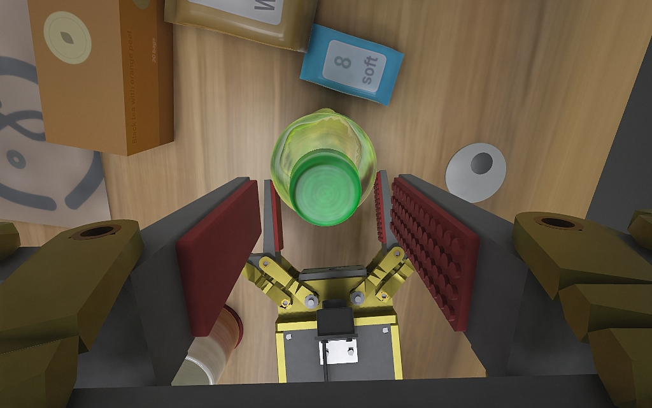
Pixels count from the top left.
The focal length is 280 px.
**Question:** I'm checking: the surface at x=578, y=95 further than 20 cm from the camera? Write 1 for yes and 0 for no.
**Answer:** 1

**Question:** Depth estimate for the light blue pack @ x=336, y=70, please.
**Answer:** 26.4 cm.

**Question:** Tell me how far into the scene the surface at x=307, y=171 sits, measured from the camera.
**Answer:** 10.9 cm.

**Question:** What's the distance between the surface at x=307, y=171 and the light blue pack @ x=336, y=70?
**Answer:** 19.2 cm.

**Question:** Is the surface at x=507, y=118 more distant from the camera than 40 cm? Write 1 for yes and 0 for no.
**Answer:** 0

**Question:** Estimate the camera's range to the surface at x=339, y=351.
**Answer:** 20.4 cm.

